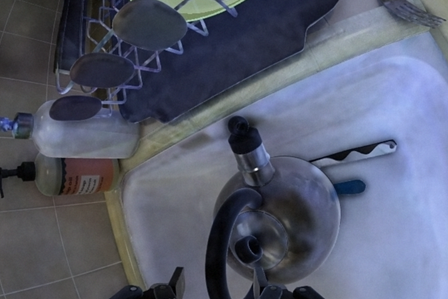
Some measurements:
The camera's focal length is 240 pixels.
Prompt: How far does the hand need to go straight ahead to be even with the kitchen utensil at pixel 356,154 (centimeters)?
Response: 13.7cm

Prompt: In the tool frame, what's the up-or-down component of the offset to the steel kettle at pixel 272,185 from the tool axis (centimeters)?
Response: up by 7.1cm

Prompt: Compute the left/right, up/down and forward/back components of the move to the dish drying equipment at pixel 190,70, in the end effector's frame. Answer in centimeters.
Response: left by 3.3cm, up by 19.9cm, forward by 5.7cm

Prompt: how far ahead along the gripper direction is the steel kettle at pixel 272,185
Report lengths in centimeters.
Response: 8.5cm

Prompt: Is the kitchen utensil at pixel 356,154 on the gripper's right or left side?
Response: right

